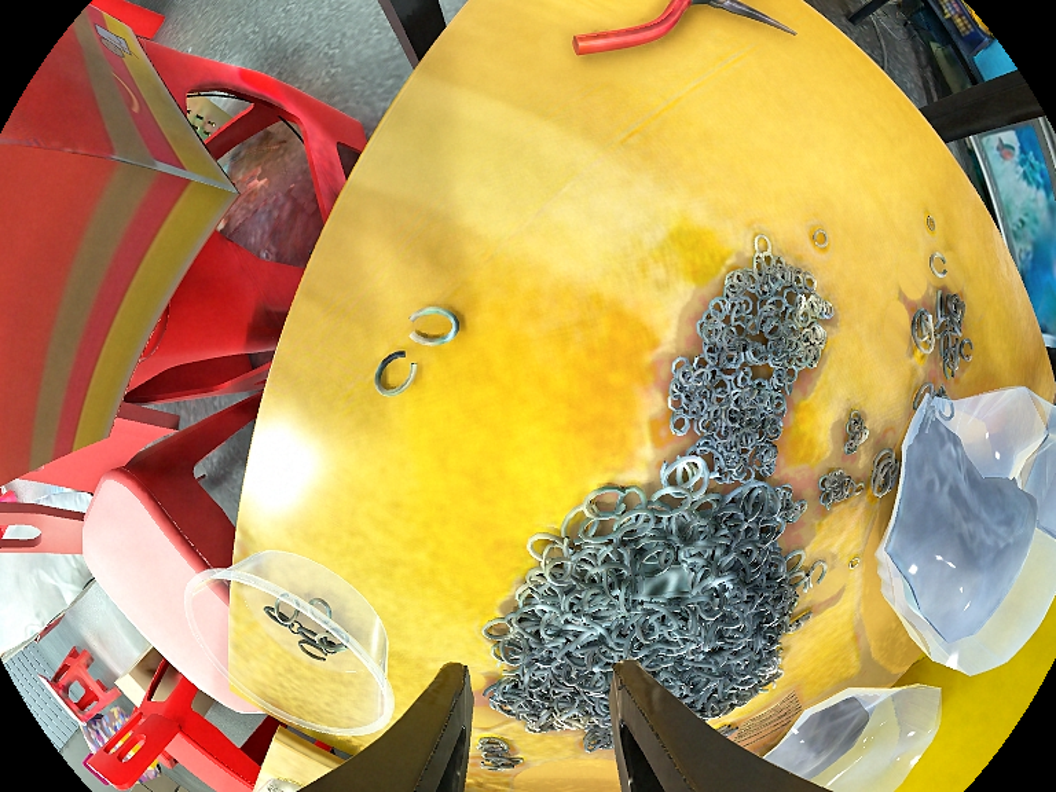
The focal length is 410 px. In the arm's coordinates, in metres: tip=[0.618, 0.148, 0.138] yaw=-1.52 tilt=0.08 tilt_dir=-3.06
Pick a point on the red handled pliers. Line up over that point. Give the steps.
Red handled pliers: at (591, 40)
Spot straight below the gripper: (535, 504)
Error right in the image ≈ 0.021 m
Error up in the image ≈ 0.185 m
Image right, in the arm's axes = (cos(yaw), sin(yaw)) = (cos(-1.52), sin(-1.52)) = (0.051, -0.999)
Image up, in the arm's axes = (-sin(yaw), cos(yaw)) = (0.999, 0.051)
Move = error right * image right + error up * image up = 0.021 * (0.051, -0.999) + 0.185 * (0.999, 0.051) = (0.186, -0.012) m
Goal = tip + move = (0.618, 0.148) + (0.186, -0.012) = (0.804, 0.136) m
Length of the move = sqrt(0.186^2 + (-0.012)^2) = 0.186 m
Lined up before moving (within 0.02 m)? 0.186 >= 0.02, so no
